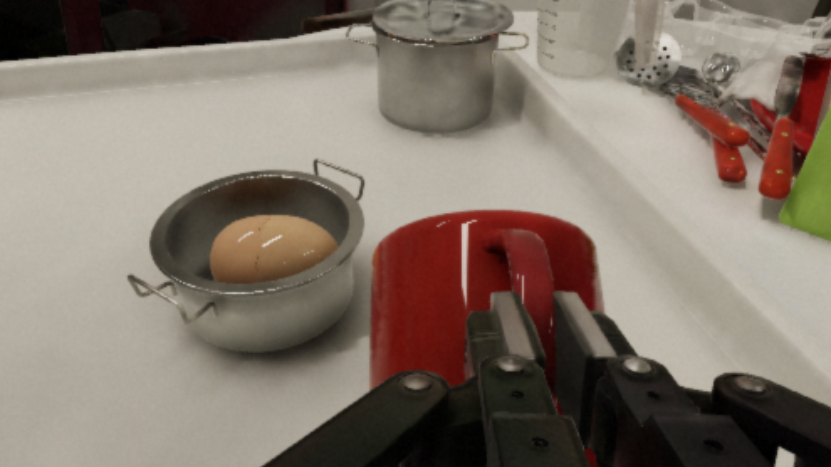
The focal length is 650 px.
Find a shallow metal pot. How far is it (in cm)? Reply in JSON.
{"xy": [281, 306], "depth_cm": 28.8}
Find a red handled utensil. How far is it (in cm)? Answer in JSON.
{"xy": [727, 131], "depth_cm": 44.3}
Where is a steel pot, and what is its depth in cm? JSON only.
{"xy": [412, 73], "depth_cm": 45.4}
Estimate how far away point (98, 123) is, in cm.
49.2
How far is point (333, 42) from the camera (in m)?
0.568
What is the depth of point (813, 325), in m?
0.328
